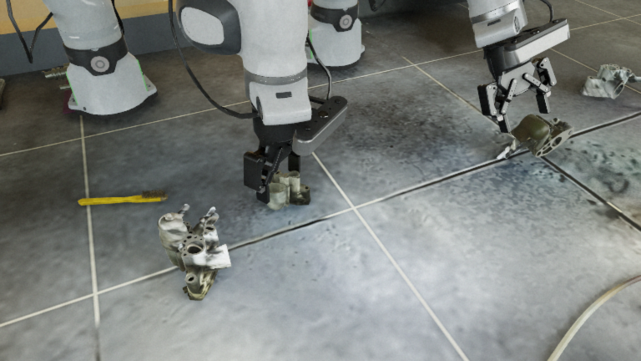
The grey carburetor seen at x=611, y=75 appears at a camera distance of 1005 mm.
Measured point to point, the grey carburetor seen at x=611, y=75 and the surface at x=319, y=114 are 814 mm apart.
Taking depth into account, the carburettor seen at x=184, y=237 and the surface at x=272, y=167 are 165 mm apart.
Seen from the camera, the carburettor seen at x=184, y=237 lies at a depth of 613 mm.
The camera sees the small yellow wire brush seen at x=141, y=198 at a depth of 749 mm.
